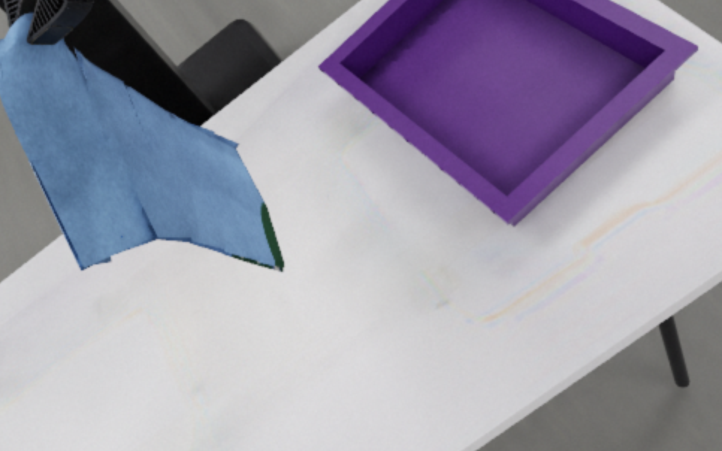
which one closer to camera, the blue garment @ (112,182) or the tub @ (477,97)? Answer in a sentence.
Pretty sure it's the blue garment.

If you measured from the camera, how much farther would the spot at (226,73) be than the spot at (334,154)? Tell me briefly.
Approximately 32.7 inches.

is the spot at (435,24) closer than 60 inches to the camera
yes

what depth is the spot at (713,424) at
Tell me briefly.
56.3 inches or so.

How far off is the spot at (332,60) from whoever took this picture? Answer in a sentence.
The camera is 38.7 inches from the spot at (332,60).

